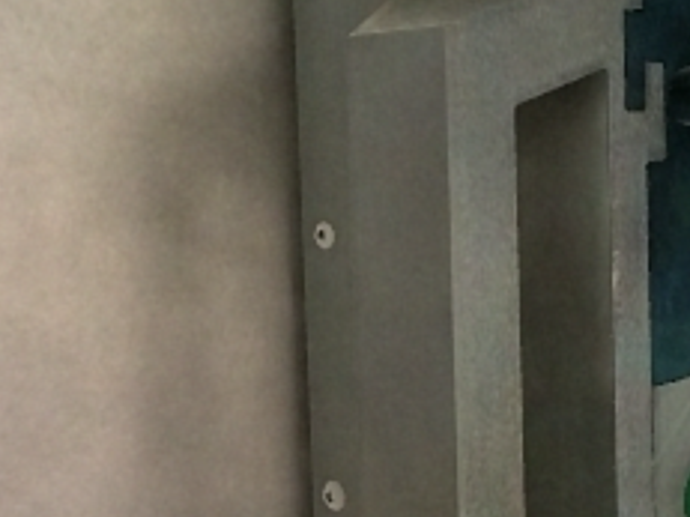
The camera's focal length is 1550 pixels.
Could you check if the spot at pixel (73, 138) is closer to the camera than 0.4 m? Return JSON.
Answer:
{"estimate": true}
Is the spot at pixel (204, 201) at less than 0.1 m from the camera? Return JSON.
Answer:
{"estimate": false}
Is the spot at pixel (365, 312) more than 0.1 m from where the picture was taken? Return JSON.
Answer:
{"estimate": true}
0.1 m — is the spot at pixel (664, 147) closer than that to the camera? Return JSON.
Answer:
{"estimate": false}
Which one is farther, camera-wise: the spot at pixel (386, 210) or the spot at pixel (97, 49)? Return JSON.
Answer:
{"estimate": "spot at pixel (97, 49)"}
